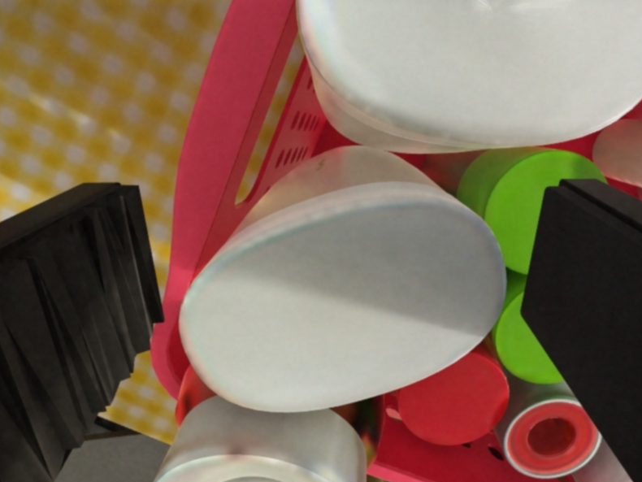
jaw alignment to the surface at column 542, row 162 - 61 millimeters right, 4 millimeters up
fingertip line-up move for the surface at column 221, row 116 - 30 millimeters left, 20 millimeters up
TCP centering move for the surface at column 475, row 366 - 46 millimeters right, 65 millimeters down
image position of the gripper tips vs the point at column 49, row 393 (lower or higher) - higher
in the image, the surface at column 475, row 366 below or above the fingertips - below
